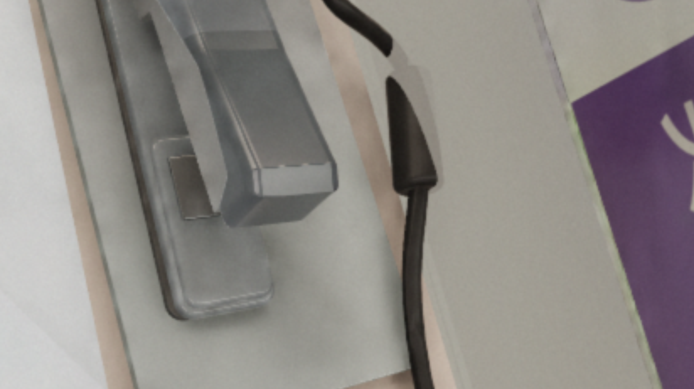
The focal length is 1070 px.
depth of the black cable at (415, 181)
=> 327 mm
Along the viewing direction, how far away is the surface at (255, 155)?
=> 251 mm
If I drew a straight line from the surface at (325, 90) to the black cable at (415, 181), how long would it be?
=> 42 mm
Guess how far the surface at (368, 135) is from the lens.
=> 349 mm
